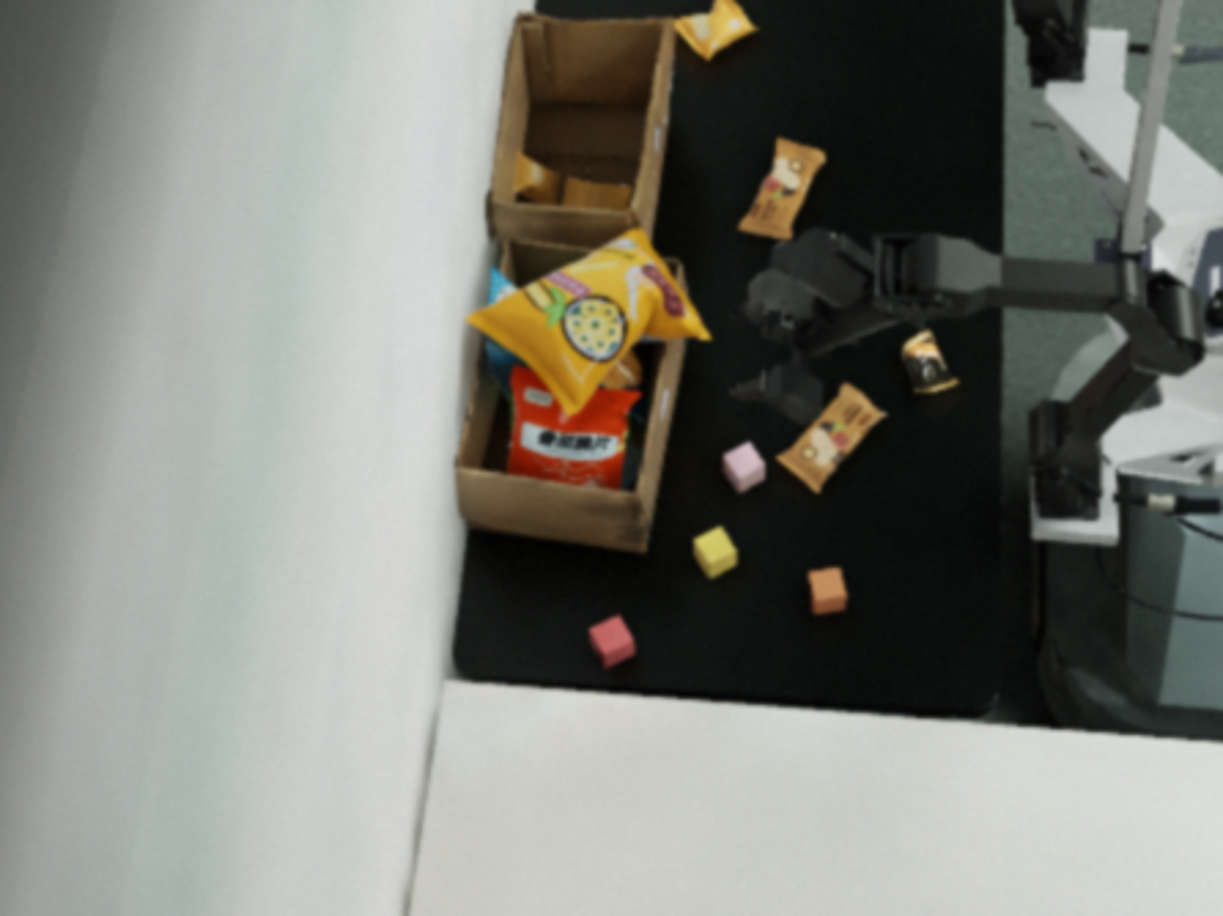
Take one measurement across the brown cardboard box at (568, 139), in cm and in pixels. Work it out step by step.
Actual size ≈ 19.4 cm
Edges: (496, 133), (662, 147)
Size in pixels = √((662 − 496)² + (147 − 133)²) = 167 px
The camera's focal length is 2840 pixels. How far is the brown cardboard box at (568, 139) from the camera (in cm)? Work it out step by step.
Depth = focal length × actual size / size in pixels = 2840 × 19.4 / 167 = 329.9 cm
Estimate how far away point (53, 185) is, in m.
1.47
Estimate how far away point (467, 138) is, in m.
3.08
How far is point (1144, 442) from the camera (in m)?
3.14
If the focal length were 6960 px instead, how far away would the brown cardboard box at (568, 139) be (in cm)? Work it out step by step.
Depth = focal length × actual size / size in pixels = 6960 × 19.4 / 167 = 808.5 cm
